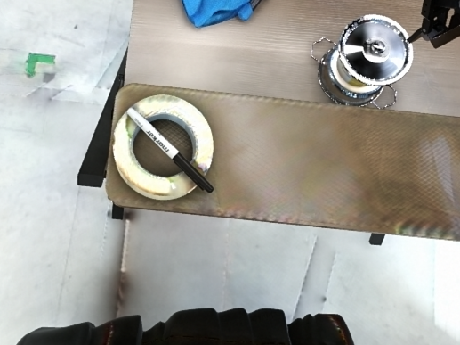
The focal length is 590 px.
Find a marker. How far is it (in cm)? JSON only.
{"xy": [164, 141], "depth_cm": 66.2}
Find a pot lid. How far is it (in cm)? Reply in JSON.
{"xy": [377, 61], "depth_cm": 76.1}
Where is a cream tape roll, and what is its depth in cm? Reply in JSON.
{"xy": [125, 143], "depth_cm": 67.2}
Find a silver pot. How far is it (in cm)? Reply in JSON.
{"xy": [347, 97], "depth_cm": 82.5}
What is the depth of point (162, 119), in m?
0.701
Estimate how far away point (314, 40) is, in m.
0.864
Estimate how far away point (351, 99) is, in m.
0.827
